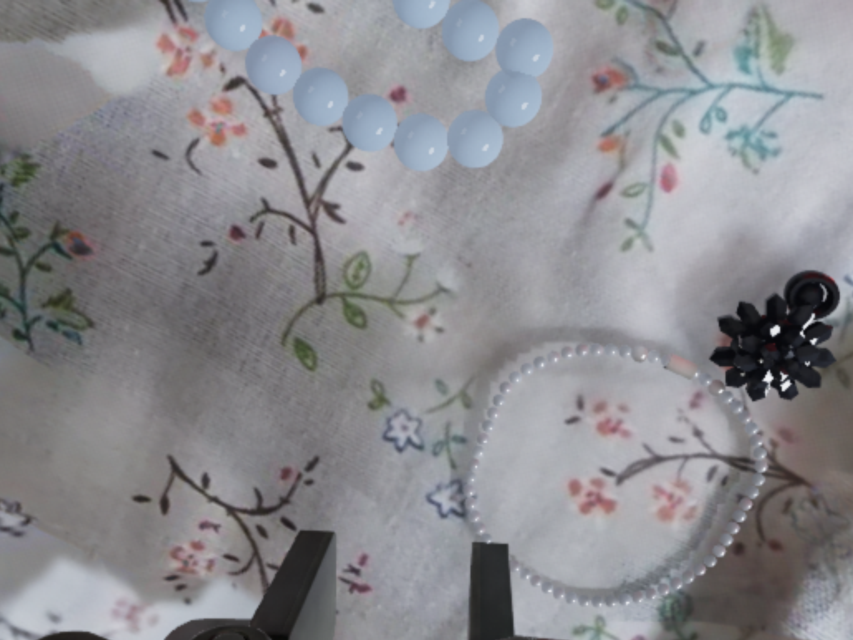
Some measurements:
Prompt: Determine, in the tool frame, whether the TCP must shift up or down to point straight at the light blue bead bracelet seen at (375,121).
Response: up

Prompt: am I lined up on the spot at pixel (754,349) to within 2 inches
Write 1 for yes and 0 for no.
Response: 0

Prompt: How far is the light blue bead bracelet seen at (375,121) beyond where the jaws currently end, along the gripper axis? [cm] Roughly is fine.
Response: 3

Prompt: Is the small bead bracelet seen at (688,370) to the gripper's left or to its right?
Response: right

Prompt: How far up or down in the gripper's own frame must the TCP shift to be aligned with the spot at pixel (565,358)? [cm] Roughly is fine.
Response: 4 up

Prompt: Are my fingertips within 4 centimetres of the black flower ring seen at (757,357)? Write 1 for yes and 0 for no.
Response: 0

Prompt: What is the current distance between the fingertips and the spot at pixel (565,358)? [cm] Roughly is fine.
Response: 6

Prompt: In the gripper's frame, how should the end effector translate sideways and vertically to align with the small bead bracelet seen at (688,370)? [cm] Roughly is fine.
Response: 6 to the right and 3 up

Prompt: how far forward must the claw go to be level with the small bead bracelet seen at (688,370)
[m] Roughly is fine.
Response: 0.04

